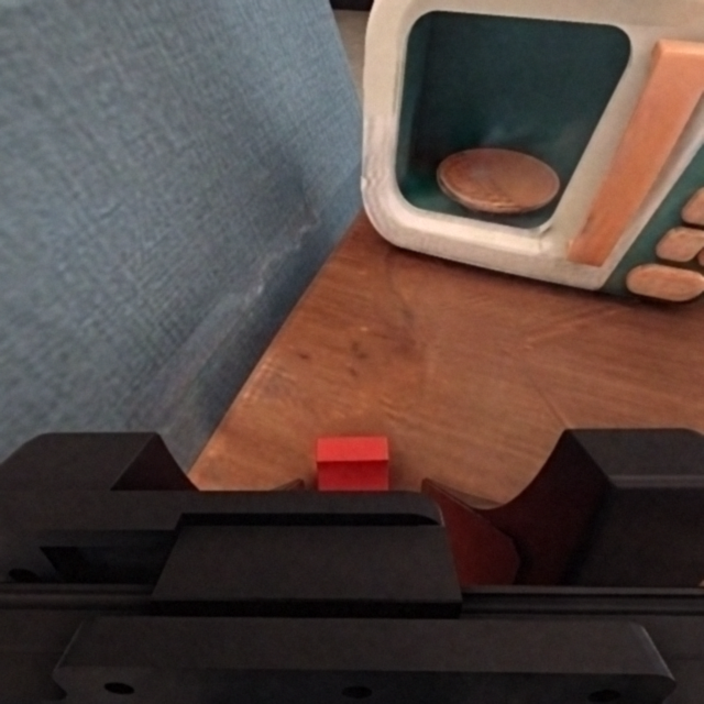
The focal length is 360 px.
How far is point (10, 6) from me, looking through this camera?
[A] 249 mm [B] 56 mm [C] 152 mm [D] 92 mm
[C]
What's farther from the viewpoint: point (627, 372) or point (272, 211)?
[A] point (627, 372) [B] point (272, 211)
[B]
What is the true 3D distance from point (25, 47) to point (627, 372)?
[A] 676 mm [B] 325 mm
[B]
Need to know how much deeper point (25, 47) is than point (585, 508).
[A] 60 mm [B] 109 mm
[B]
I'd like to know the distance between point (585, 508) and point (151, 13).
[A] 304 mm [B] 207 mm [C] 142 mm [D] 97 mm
[A]
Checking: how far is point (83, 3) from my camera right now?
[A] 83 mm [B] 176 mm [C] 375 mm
[B]
